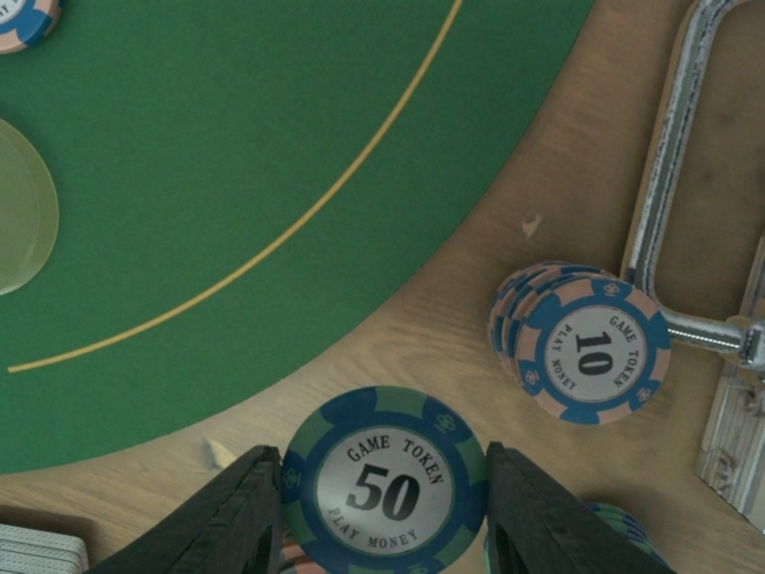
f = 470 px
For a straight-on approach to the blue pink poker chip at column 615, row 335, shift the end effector 2 inches right and 0 inches up.
